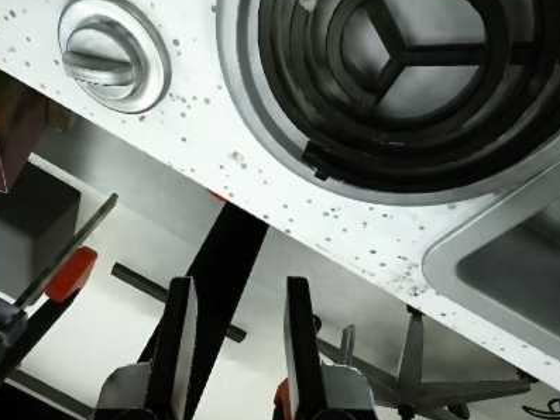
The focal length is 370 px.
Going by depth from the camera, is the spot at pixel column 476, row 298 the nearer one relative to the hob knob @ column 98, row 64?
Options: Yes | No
No
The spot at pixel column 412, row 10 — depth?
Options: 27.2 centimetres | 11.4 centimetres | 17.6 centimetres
11.4 centimetres
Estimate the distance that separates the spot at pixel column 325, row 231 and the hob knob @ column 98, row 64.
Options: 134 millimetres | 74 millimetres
134 millimetres
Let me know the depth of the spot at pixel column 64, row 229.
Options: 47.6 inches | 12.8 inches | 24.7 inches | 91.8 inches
47.6 inches
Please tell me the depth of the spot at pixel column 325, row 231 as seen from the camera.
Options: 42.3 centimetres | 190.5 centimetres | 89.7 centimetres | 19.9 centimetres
19.9 centimetres
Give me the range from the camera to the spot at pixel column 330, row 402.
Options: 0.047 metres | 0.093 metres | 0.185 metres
0.093 metres
